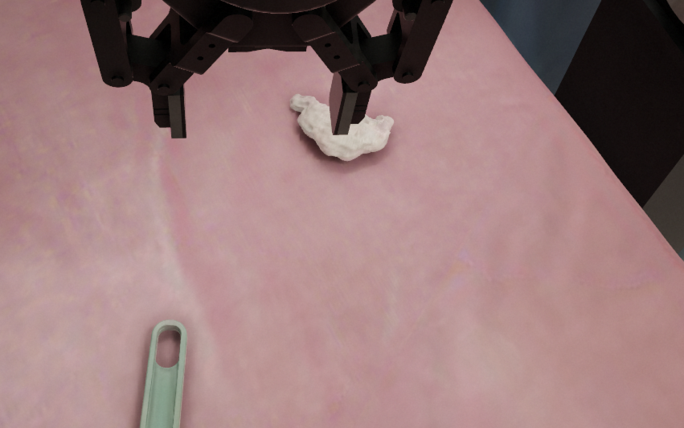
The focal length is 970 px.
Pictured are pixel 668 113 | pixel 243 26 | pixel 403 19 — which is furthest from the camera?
pixel 668 113

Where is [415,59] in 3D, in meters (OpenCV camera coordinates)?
(0.030, -0.063, 0.397)

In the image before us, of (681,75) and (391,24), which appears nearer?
(391,24)

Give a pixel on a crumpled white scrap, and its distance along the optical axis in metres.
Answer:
(375, 139), 0.647 metres

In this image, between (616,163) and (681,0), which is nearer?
(681,0)

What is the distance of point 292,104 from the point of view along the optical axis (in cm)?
66.5

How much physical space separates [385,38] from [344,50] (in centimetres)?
3.8

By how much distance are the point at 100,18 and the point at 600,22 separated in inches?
21.69

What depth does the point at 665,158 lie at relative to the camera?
0.791 meters

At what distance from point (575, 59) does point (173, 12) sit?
54.9 cm

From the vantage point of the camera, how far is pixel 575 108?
0.890 meters

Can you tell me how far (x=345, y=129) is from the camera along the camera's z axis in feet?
1.452

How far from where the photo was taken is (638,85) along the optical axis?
79.0cm

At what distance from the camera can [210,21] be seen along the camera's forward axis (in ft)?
1.180

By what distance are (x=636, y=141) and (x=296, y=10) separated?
0.561 meters

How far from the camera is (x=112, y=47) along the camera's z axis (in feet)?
1.218

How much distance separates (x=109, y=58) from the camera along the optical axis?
0.377 meters

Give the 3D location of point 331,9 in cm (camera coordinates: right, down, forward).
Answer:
(-0.4, -7.7, 36.5)
